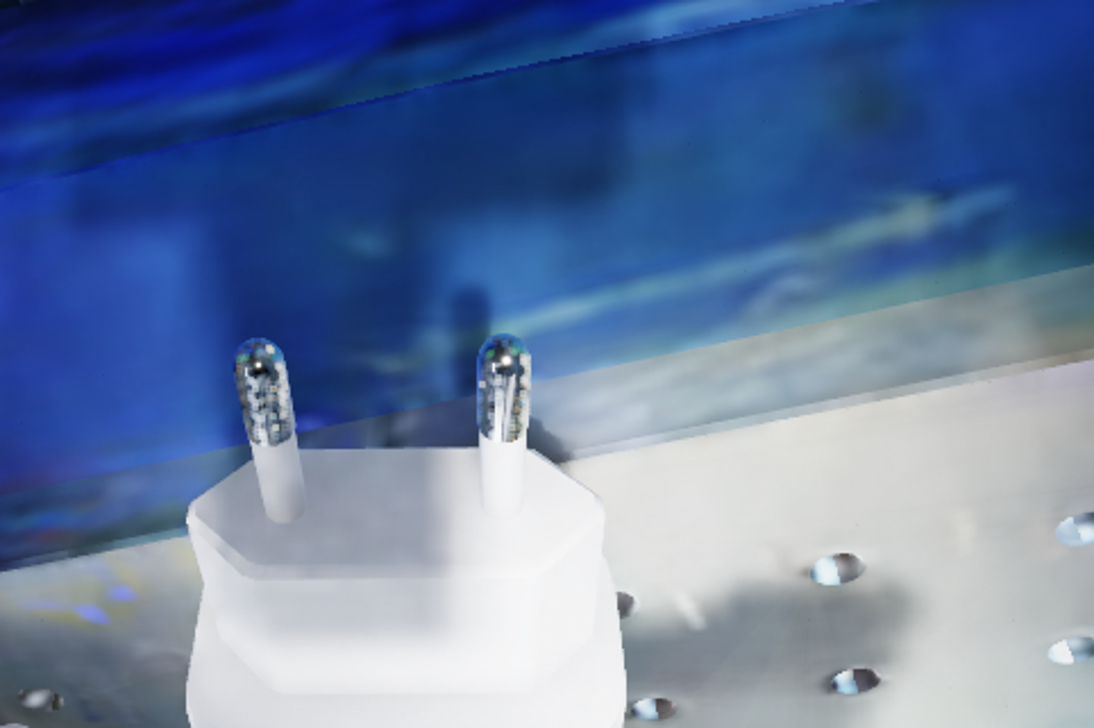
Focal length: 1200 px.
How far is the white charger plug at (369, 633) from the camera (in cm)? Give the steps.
Actual size ~ 4.0 cm
Endpoints: (195, 633), (619, 633)
Apparent size = 619 - 195 = 424 px
Distance from the camera = focal length * actual size / apparent size = 1200 * 4.0 / 424 = 11.3 cm
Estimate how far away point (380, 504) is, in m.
0.101
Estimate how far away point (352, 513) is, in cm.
10.0
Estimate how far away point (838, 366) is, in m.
0.116
